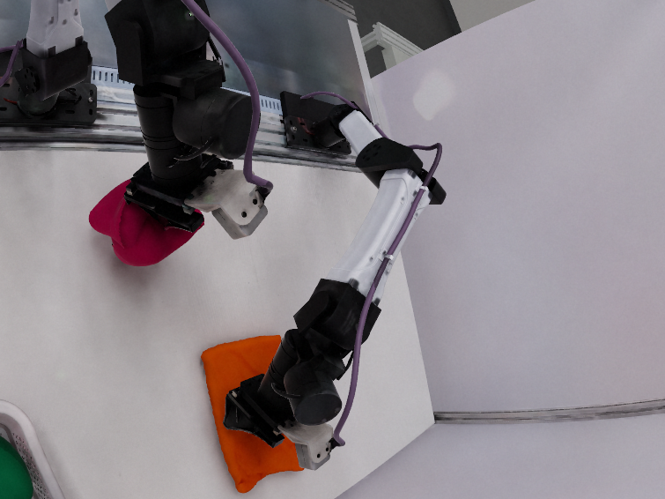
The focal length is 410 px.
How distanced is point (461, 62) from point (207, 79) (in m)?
0.894

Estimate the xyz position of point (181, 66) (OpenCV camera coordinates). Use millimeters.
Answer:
(-132, -158, 315)

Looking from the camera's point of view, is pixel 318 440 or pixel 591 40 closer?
pixel 318 440

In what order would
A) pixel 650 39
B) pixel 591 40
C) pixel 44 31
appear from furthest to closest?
pixel 591 40
pixel 650 39
pixel 44 31

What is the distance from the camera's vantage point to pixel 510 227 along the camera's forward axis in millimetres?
940

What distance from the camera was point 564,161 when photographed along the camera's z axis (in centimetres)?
83.6

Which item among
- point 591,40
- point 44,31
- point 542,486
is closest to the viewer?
point 44,31

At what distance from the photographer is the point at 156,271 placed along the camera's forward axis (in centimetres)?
59.7

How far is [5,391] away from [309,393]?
40.4 centimetres

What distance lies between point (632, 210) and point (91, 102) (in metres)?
1.063

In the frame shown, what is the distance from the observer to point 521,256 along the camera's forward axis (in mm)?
924

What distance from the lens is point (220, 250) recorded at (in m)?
0.693

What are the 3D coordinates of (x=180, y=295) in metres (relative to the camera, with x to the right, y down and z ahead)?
(-0.243, 0.071, 0.619)

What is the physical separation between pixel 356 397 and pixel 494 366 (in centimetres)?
39.7

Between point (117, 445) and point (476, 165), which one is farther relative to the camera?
point (476, 165)

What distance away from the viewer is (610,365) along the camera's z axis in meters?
0.773

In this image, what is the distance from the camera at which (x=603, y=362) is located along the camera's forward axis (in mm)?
785

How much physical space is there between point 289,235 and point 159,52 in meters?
0.550

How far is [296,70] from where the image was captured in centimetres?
93.3

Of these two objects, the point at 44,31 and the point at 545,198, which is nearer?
the point at 44,31

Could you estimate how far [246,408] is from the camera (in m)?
0.520

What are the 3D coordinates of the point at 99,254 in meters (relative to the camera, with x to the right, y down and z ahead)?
(-0.342, 0.004, 0.535)

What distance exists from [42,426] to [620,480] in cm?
91.0
